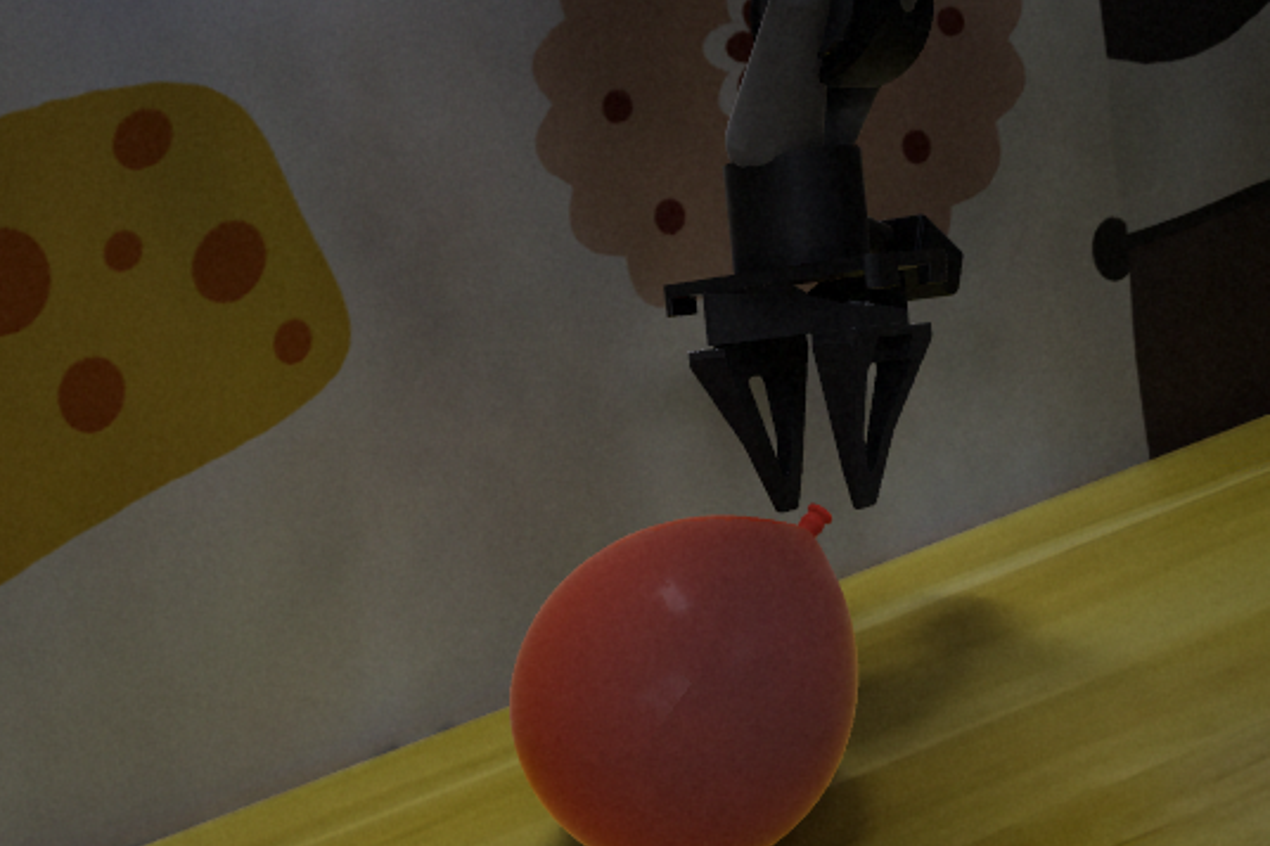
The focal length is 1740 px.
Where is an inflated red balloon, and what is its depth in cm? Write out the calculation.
Position in the image: (728, 681)
Edge pixels: (512, 731), (857, 662)
Apparent size = √((857 - 512)² + (731 - 662)²) = 352 px
Physical size ≈ 13.3 cm
Distance from the camera = focal length · physical size / apparent size = 1740 · 13.3 / 352 = 65.7 cm
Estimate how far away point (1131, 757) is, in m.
0.69
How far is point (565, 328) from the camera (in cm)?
84.2
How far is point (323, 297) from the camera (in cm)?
78.8
